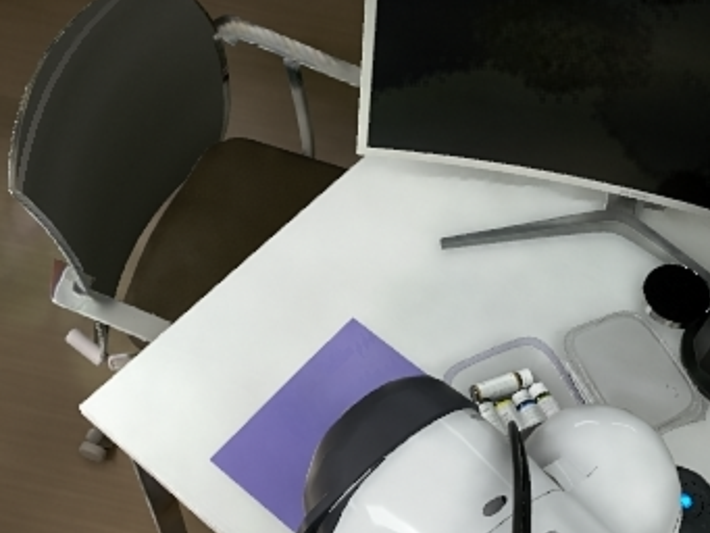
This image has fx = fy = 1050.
Q: Say the depth of the spot at (188, 350). Round it. Don't use digits.
A: One hundred thirty-two centimetres.
Q: Of the two, the spot at (706, 506) and the chair at (105, 157), which is closest to the camera?
A: The spot at (706, 506).
Q: the spot at (350, 94) vs the spot at (136, 442), which is further away
A: The spot at (350, 94).
Q: Along the viewing direction, how far away is the spot at (550, 269)? Round it. Don't use digits.
A: One hundred forty centimetres.
Q: i need the depth for the spot at (411, 238)
Round it. Don't use digits.
A: One hundred forty-two centimetres.
Q: What's the range from the camera to the spot at (15, 392)? Round it. Don't use digits.
A: Two hundred eight centimetres.
Q: Straight-line distance, the spot at (550, 269) to the spot at (411, 238)? Round it. Don't use digits.
A: Nineteen centimetres.
